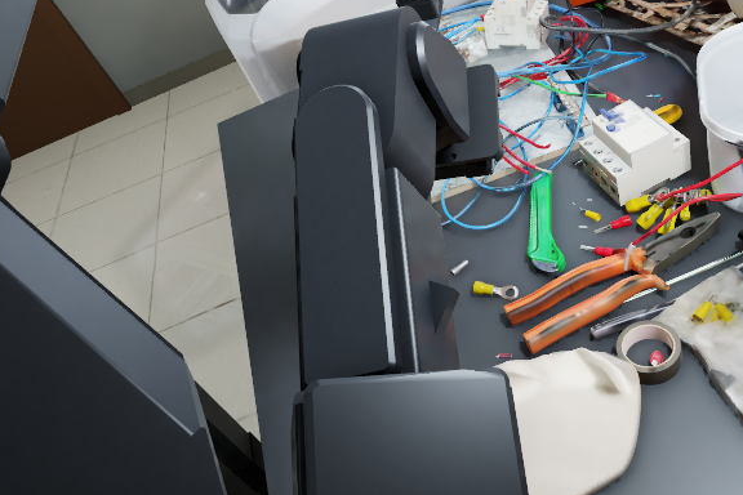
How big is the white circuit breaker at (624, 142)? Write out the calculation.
True size ≈ 10.1 cm
Edge pixels: (598, 116), (666, 184)
Apparent size = sqrt((666 - 598)^2 + (184 - 116)^2) = 96 px
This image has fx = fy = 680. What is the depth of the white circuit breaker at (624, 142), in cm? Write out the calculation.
Distance = focal length * true size / apparent size = 680 * 10.1 / 96 = 71.5 cm
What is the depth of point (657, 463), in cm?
52.4
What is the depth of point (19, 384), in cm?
24.6
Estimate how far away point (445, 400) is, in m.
0.26
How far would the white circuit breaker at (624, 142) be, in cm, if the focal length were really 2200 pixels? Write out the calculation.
Distance = focal length * true size / apparent size = 2200 * 10.1 / 96 = 231.5 cm
